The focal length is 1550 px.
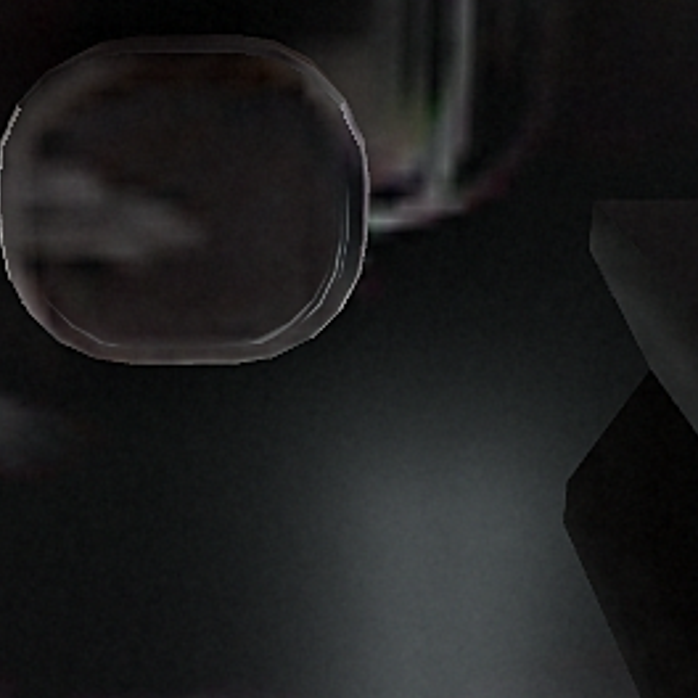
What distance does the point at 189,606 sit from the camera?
0.186 meters

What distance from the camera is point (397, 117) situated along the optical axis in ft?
0.572

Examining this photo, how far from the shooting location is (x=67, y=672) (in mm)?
187

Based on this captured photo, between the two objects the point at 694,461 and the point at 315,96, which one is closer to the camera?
the point at 694,461

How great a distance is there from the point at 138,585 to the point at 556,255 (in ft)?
0.205

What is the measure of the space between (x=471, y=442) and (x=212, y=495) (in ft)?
0.102

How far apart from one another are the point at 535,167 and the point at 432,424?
0.031m

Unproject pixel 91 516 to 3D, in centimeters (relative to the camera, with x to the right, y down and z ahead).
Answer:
(-3.1, 2.0, 18.3)

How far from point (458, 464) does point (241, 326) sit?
0.164ft

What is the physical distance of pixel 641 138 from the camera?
0.176 metres

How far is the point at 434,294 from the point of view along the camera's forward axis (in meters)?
0.179

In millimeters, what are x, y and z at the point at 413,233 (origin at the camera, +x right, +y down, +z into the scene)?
(7, -13, 177)

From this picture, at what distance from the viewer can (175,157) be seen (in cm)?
13.8

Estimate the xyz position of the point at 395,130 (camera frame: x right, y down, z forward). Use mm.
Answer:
(5, -24, 175)

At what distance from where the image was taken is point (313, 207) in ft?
0.460

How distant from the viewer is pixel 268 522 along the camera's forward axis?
7.26 inches

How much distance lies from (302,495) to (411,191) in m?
0.038

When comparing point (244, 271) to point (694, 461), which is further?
point (244, 271)

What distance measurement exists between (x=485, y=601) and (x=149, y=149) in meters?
0.078

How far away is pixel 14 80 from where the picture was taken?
17.1cm
